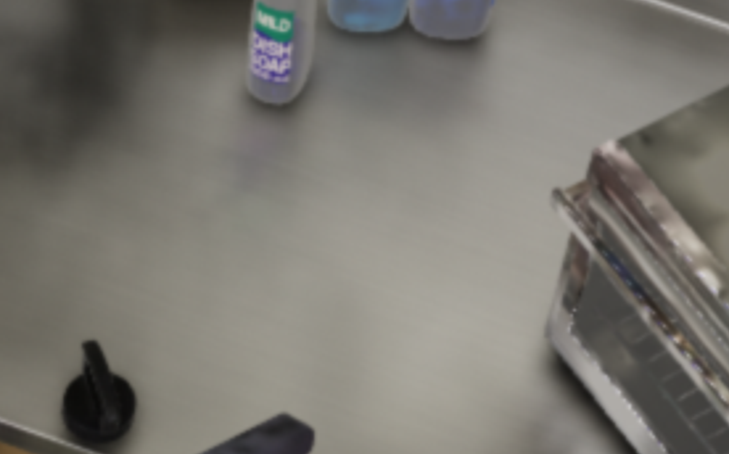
1. How much distance separates the camera from the clear soap bottle @ (281, 51) (m)?
3.85 meters, roughly.
2. Say the depth of the spot at pixel (173, 452). Answer in m.
Its depth is about 3.68 meters.
3. Checking: how far is the spot at pixel (112, 442) from my camera right now (m)?
Maybe 3.68 meters.
4. What is the distance between the camera and the spot at pixel (349, 281) (m)?
Estimated at 3.81 meters.
5. What's the depth of the spot at pixel (651, 80) in this frame (m)?
Roughly 4.00 meters from the viewpoint.
6. Depth reading at the spot at pixel (130, 120) (m)?
Estimated at 3.89 meters.
7. Estimate the distance from the camera to the spot at pixel (223, 349). Answer in m.
Its depth is about 3.75 meters.
